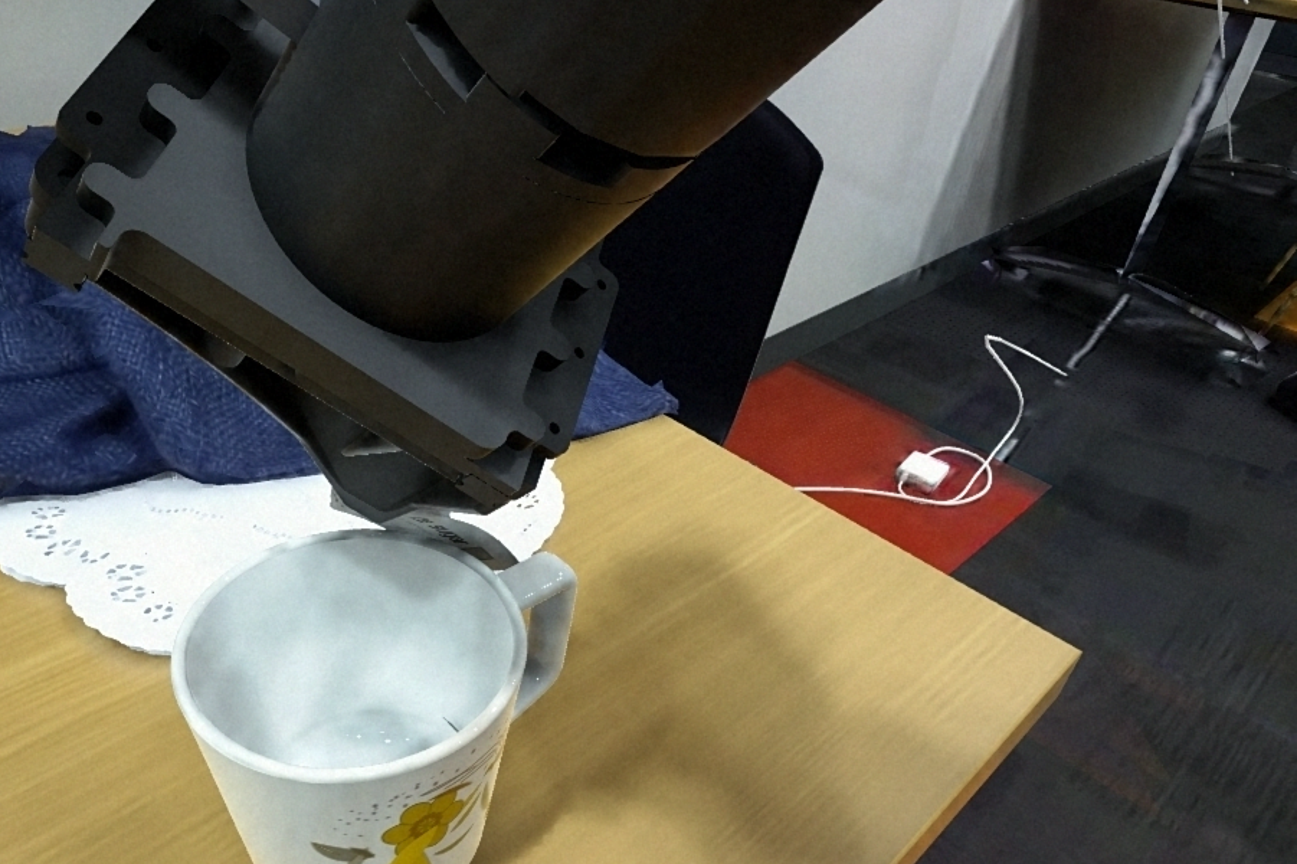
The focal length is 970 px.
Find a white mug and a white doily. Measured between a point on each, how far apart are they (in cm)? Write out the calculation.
White mug: at (353, 755), depth ≈ 33.5 cm
White doily: at (213, 550), depth ≈ 42.0 cm
Gap across the image ≈ 10.4 cm
Depth gap = 42.0 - 33.5 = 8.5 cm
Total distance = √(gap across the image² + depth gap²) = √(10.4² + 8.5²) = 13.4 cm
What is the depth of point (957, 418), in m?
2.000
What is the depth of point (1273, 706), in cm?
140.7
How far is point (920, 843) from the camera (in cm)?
34.1
